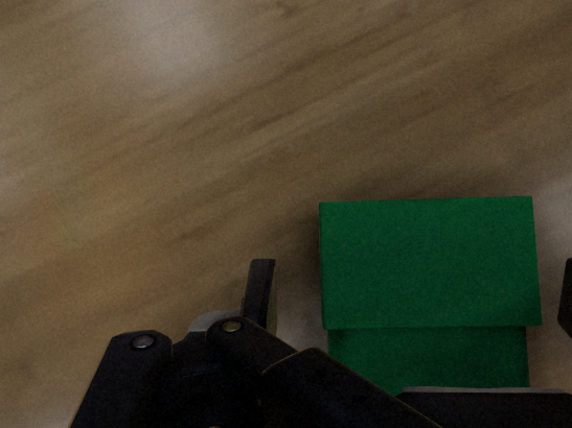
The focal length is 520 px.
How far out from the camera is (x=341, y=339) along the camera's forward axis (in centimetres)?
15.4

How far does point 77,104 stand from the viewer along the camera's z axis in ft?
0.65

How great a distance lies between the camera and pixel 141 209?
0.19 metres

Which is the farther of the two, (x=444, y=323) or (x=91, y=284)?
(x=91, y=284)

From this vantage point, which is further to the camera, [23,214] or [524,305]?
[23,214]

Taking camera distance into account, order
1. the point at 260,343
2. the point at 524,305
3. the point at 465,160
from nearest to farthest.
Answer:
1. the point at 260,343
2. the point at 524,305
3. the point at 465,160

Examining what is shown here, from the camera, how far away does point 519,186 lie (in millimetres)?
184

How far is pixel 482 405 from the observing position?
93 millimetres

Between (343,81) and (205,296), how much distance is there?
0.307ft

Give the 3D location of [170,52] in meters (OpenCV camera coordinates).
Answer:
(-0.044, -0.061, 0.197)

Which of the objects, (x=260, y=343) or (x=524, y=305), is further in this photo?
(x=524, y=305)

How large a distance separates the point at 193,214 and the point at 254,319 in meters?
0.07

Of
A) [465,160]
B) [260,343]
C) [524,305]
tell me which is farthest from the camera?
[465,160]

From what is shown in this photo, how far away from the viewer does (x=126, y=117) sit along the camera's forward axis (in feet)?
0.64

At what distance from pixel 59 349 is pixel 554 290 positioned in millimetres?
176

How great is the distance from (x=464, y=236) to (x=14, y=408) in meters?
0.17

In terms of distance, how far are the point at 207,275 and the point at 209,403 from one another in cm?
7.7

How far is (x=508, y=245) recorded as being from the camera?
5.95 inches

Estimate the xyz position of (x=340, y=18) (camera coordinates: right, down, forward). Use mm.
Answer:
(20, -74, 195)

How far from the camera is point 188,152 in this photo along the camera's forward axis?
0.631ft

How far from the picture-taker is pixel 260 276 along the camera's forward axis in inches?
5.75

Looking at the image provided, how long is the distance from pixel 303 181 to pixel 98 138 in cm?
7.8

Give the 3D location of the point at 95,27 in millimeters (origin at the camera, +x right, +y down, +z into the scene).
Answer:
(-73, -72, 200)
